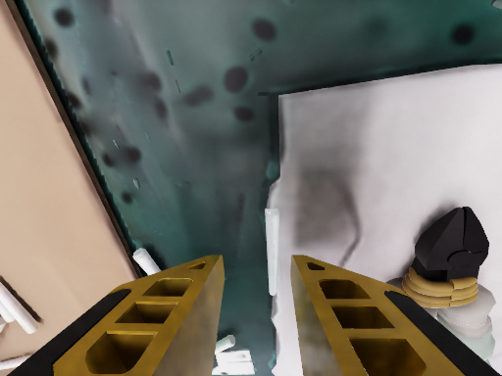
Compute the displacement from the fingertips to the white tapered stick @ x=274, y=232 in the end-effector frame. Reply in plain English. The move that takes the tool tip to the white tapered stick @ x=274, y=232, in its own frame, is 0.7cm right, 1.1cm up and 0.7cm forward.
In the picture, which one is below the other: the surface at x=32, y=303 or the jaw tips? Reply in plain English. The surface at x=32, y=303 appears below the jaw tips in the picture.
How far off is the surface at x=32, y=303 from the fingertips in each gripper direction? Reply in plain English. The gripper-frame move from the fingertips to the surface at x=32, y=303 is 12.0cm left, 4.3cm down and 1.0cm forward.
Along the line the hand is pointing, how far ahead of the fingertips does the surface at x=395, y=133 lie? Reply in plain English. The surface at x=395, y=133 lies ahead of the gripper tips, along the gripper axis, by 0.8cm.
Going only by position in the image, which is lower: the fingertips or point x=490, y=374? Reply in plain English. In the image, point x=490, y=374 appears lower than the fingertips.
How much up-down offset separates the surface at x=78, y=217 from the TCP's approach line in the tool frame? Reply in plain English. In the end effector frame, the vertical misalignment between the approach axis and the surface at x=78, y=217 is 1.5cm up.
